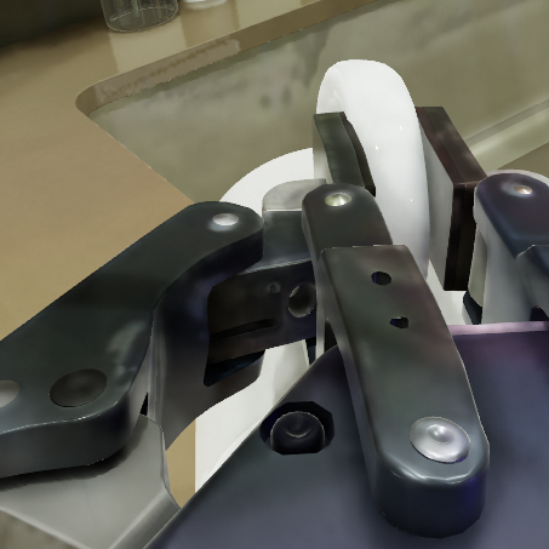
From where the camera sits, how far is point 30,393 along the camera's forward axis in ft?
0.293

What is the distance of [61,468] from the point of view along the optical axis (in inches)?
3.56

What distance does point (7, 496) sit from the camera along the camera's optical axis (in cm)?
8.7

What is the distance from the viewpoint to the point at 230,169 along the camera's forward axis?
2.323 ft

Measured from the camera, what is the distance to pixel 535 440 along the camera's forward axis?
88mm

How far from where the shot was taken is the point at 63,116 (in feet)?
1.824

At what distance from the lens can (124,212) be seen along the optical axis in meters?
0.443

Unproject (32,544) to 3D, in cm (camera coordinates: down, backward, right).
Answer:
(2.7, -8.6, -2.5)

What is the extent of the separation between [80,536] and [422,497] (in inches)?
1.32

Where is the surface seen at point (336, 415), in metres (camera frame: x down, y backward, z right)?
(0.015, -0.092, 0.007)

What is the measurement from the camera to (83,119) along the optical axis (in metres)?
0.548

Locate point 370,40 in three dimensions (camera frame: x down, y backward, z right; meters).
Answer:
(-0.214, -0.732, 0.087)

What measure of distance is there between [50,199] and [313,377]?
1.301 feet

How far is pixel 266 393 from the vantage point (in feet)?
0.540
